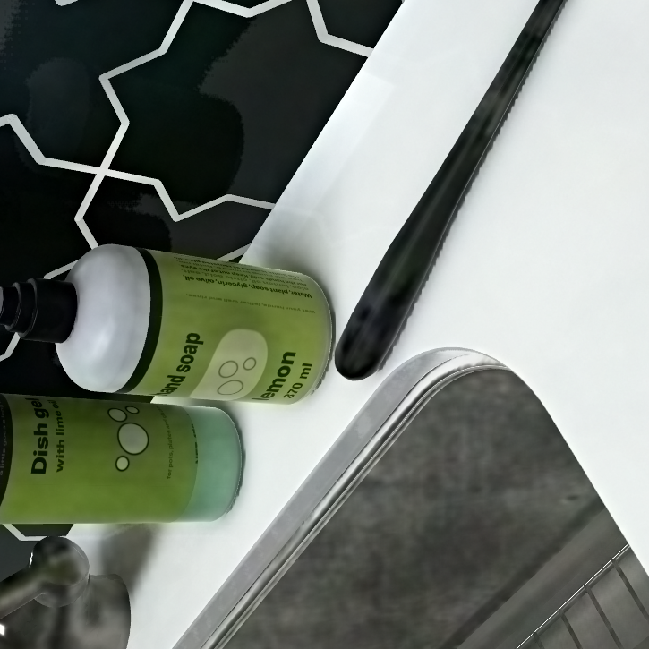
grip width for the green white bottle at x=134, y=333 ... 6.6 cm
object length the green white bottle at x=134, y=333 ... 12.6 cm
camera-to-tap handle at x=51, y=582 distance ... 52.8 cm
the green white bottle at x=134, y=333 range from camera ... 43.9 cm
